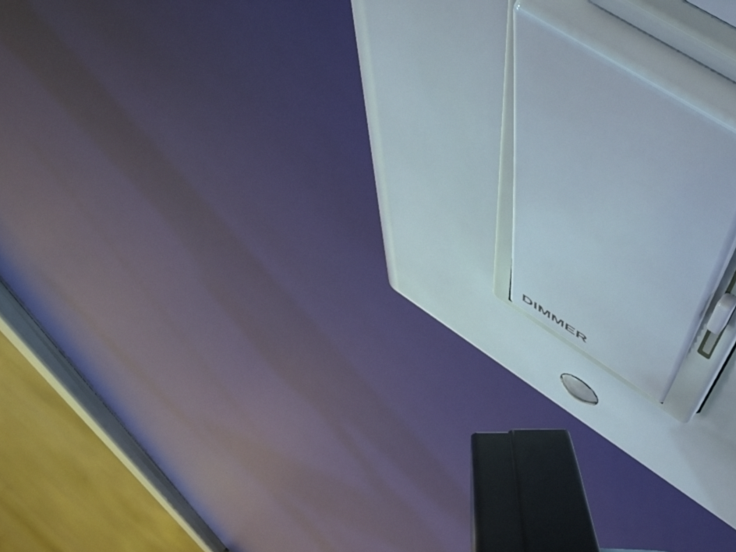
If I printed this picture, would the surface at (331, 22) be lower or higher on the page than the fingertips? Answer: higher
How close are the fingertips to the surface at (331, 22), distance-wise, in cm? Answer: 6.8cm
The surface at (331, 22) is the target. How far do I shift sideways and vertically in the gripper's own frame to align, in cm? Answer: 2.4cm left, then 6.0cm up
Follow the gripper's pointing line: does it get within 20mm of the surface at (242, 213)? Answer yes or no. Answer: no
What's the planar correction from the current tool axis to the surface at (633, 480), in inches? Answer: 1.0in right, then 0.8in down
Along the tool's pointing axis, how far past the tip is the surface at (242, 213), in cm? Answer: 9.8cm
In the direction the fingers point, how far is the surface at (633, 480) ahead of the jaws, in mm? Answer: 51mm
